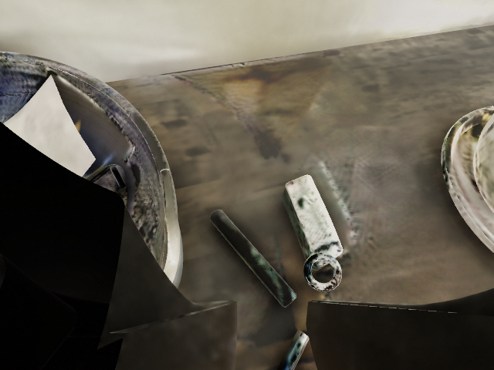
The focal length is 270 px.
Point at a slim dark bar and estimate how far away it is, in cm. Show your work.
Position in the image: (220, 219)
Endpoints: (212, 212), (291, 302)
Size in pixels = sqrt((291 - 212)**2 + (302 - 212)**2) = 120 px
Actual size ~ 7.0 cm
Distance from the camera = focal length * actual size / size in pixels = 270 * 7.0 / 120 = 15.8 cm
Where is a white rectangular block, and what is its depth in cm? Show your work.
Position in the image: (311, 229)
Endpoints: (299, 177), (331, 290)
Size in pixels = sqrt((331 - 299)**2 + (290 - 177)**2) = 117 px
Actual size ~ 7.0 cm
Distance from the camera = focal length * actual size / size in pixels = 270 * 7.0 / 117 = 16.2 cm
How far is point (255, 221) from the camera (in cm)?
18.2
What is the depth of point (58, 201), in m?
0.017
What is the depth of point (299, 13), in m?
0.247
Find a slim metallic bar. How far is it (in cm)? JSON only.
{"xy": [296, 353], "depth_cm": 13.8}
